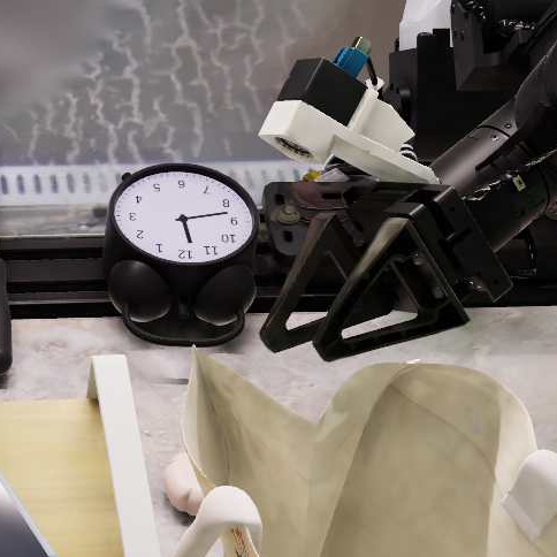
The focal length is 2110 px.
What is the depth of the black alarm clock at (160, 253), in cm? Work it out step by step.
True size ≈ 9.4 cm
Edge pixels: (102, 250), (254, 258)
Apparent size = √((254 − 102)² + (258 − 250)²) = 152 px
Distance = focal length × true size / apparent size = 2110 × 9.4 / 152 = 130.5 cm
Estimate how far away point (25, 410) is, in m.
0.814
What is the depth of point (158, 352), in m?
1.305
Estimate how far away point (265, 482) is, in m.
0.941
